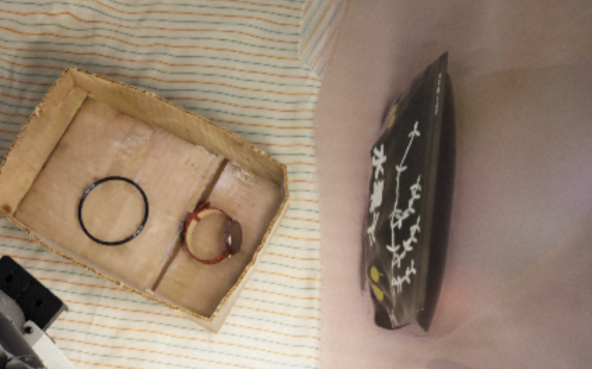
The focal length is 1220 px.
Input: From this vantage point, how far off is the wristwatch near (230, 248)?
Output: 1.143m
Input: Would you say the surface at (386, 148) lies more than 2m from where the camera is? True or false?
Output: False
Input: From this vantage point, how far off is the black snack bag near (393, 200)?
Output: 1.099m
Input: Quick one: depth of the brown cardboard box near (105, 133)?
Output: 1.213m
